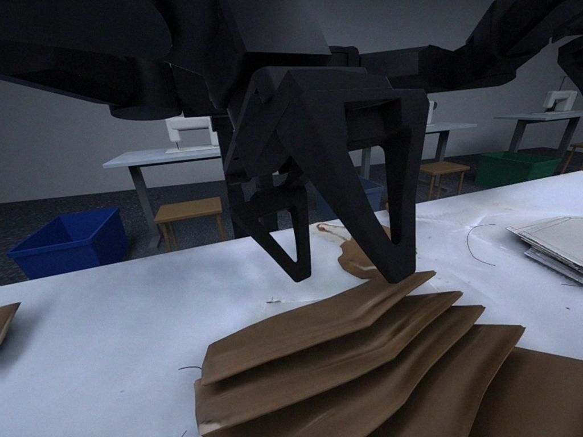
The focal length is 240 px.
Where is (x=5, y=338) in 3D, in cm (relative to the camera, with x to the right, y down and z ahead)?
(-21.5, 9.1, 18.1)

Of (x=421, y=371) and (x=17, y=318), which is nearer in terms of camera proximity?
(x=421, y=371)

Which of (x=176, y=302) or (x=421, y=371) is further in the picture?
(x=176, y=302)

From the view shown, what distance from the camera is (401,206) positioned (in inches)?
4.03

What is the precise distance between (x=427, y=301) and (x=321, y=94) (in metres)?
0.133

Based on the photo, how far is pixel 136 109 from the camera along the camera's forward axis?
446 millimetres

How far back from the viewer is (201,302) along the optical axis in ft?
0.665

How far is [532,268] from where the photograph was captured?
0.714 feet

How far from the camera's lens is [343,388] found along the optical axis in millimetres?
106

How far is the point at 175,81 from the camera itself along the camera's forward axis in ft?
1.456

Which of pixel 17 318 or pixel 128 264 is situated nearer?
pixel 17 318

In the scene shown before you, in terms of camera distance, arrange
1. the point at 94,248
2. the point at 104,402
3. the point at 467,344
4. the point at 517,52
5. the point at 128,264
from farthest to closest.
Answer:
the point at 94,248 > the point at 517,52 > the point at 128,264 > the point at 104,402 > the point at 467,344

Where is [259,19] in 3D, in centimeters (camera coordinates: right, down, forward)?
(-1.6, -10.0, 12.0)

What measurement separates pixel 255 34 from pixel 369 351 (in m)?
0.159

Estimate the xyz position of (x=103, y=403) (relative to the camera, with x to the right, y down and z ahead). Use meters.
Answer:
(-0.107, 0.105, 0.136)

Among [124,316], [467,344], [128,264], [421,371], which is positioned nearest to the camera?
[421,371]

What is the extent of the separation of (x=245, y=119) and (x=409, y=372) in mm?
132

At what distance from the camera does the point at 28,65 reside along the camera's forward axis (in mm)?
270

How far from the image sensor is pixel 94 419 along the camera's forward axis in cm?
12.9

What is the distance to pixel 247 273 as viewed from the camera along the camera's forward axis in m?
0.235

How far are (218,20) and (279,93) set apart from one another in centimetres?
8.8

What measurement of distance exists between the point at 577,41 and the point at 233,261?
0.455 meters

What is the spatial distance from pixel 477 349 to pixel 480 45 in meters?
0.616
